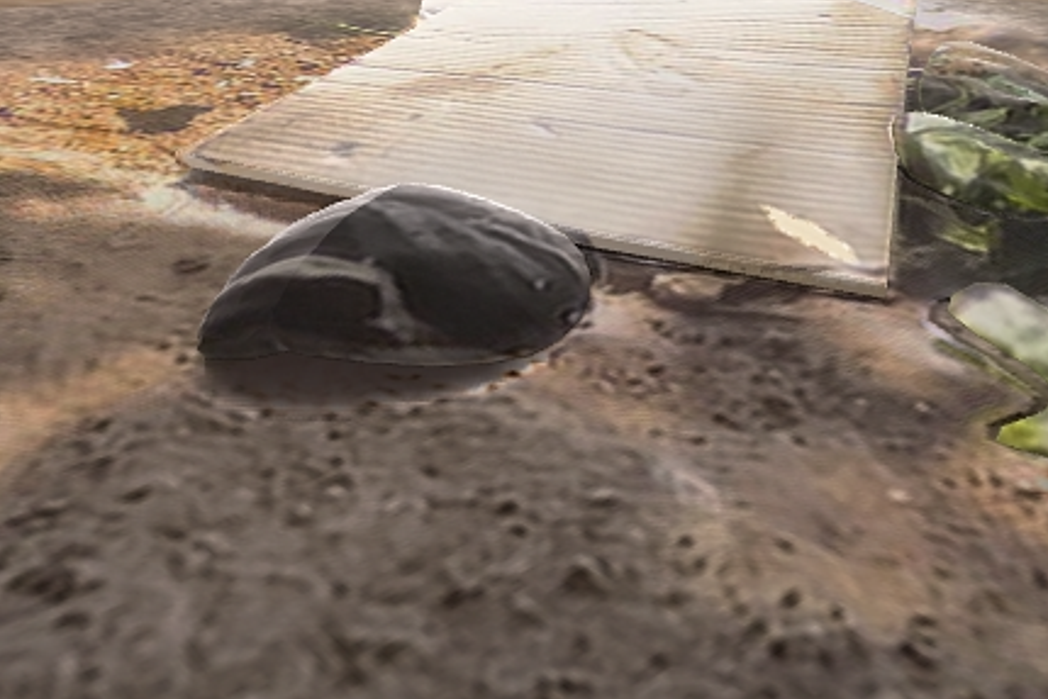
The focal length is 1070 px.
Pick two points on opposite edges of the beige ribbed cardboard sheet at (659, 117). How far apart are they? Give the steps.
True span ≈ 30.7 cm
Endpoints: (312, 81), (894, 143)
Span in the image = √((894 − 312)² + (143 − 81)²) = 585 px
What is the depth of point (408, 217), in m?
0.32
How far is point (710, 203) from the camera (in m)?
0.41
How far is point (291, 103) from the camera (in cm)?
54.0
